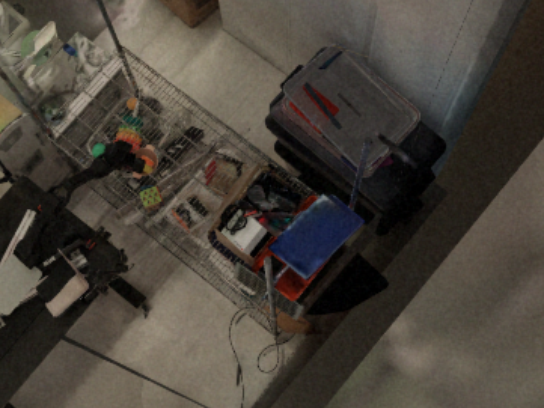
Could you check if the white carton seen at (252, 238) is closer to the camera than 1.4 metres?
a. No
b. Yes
a
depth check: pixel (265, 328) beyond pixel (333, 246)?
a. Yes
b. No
a
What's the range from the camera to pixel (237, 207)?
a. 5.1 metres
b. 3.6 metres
b
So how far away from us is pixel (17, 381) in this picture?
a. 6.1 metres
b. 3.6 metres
b
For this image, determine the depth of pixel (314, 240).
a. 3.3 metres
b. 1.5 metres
a
